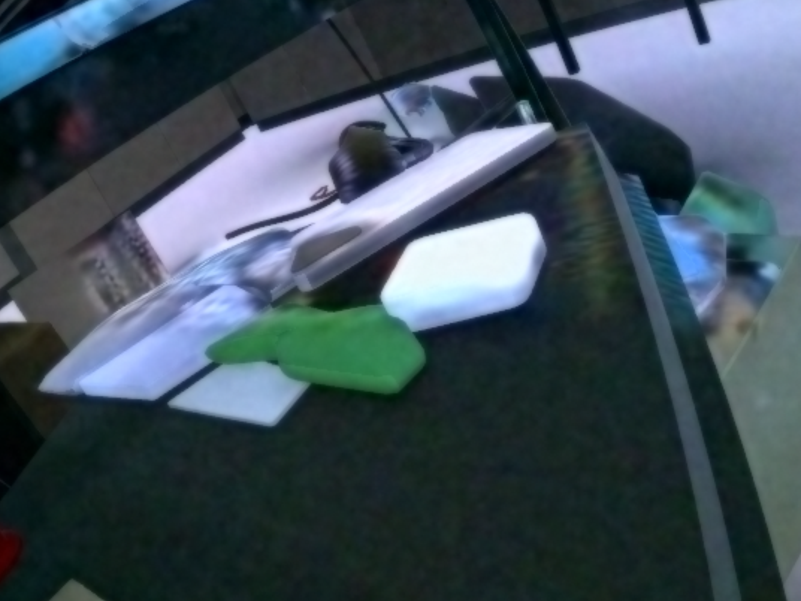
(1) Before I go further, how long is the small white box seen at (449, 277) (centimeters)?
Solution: 5.5 centimetres
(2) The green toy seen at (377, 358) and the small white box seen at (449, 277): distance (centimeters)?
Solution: 3.4 centimetres
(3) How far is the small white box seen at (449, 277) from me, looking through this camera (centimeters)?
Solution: 21.9 centimetres
